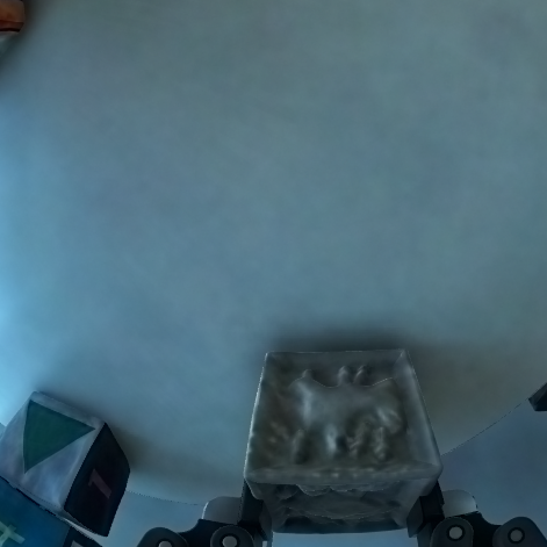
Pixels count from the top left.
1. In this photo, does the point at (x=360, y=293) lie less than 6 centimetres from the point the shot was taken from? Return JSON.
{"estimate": false}
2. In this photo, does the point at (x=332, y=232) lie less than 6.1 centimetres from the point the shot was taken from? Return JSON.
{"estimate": false}
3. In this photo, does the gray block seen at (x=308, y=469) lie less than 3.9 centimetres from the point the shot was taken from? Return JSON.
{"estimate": false}
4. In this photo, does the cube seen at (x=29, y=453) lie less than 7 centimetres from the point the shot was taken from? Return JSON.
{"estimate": false}
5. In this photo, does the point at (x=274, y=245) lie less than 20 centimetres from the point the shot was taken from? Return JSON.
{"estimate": true}
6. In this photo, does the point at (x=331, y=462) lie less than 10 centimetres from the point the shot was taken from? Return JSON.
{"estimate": true}
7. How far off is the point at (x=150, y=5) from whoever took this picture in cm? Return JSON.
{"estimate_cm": 7.9}
